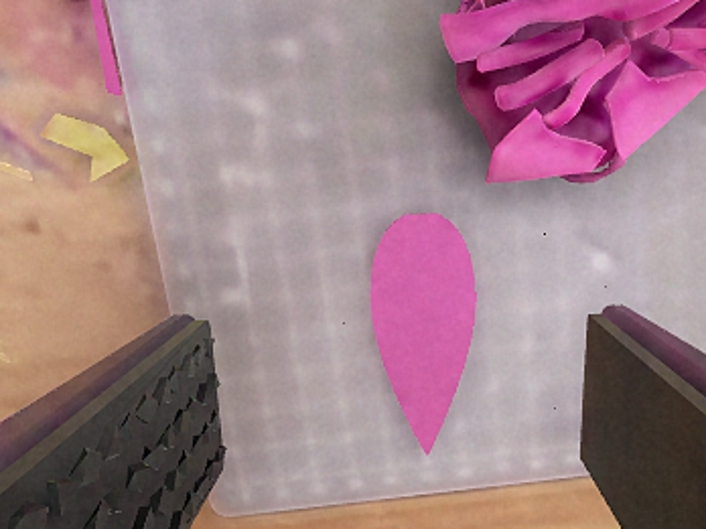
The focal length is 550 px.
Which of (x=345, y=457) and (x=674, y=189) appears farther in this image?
(x=345, y=457)

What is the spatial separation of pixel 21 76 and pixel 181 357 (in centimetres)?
10.2

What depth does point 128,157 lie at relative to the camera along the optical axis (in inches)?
5.57

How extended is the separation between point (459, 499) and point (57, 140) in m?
0.138

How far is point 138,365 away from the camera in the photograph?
6.7 centimetres

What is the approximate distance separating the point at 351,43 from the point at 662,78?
0.068m

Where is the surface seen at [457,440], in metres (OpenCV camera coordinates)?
(0.029, 0.048, 0.146)

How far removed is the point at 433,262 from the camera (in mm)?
135

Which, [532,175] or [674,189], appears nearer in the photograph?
[532,175]

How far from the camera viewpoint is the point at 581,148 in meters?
0.101

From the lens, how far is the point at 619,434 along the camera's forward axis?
6.7 centimetres

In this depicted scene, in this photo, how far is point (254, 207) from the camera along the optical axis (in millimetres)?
139

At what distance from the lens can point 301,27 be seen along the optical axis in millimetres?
131

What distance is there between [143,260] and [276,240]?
0.035 m

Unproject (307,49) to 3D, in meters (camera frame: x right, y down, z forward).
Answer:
(-0.010, -0.050, 0.131)

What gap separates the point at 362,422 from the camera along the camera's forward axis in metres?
0.147

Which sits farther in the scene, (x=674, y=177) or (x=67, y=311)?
(x=67, y=311)

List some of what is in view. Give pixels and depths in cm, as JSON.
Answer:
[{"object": "pink flower", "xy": [609, 41], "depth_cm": 9.8}, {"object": "pink petal", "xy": [429, 305], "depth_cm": 13.6}]
